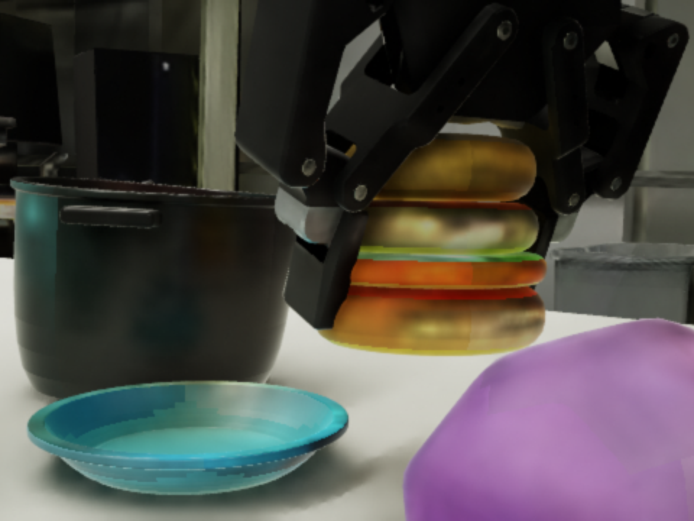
point (256, 133) depth:
25.2 cm.
the blue saucer at (145, 446) distance to camera:
30.4 cm.
lens-to-toy food at (427, 232) distance:
26.8 cm.
distance the toy food at (427, 232) to the blue saucer at (145, 446):
11.3 cm.
point (386, 414) to point (286, 139) dist:
15.9 cm.
est. distance point (519, 505) to point (346, 141):
15.0 cm.
